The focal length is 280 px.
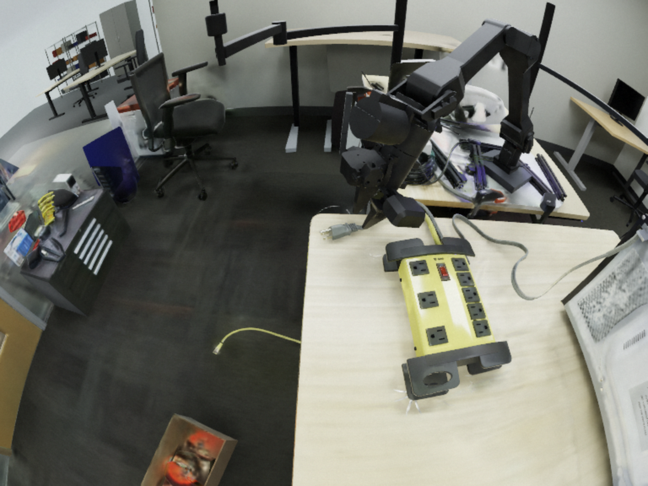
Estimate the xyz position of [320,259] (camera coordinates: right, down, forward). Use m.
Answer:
(-0.006, 0.028, 0.480)

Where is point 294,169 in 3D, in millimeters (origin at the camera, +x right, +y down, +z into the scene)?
(-211, -534, 1996)

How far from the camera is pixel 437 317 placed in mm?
365

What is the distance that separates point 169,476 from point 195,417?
0.301 metres

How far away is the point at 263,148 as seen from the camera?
2.195m

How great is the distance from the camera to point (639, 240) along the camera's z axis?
217mm

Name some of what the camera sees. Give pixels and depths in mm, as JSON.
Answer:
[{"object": "gray plug", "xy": [344, 229], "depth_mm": 500}, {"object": "grey cable", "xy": [455, 227], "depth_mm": 503}]

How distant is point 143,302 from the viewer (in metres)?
1.293

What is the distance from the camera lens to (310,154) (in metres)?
2.117

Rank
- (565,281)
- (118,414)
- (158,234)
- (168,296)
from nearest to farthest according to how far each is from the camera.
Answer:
1. (565,281)
2. (118,414)
3. (168,296)
4. (158,234)

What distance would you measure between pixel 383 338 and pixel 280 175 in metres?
1.727

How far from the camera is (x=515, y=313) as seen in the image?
0.403 m

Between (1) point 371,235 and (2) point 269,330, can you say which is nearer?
(1) point 371,235

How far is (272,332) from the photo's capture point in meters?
1.226

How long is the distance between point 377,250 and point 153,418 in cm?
121.4

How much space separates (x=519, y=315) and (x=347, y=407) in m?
0.329

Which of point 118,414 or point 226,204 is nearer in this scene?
point 118,414

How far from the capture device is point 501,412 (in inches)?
11.90
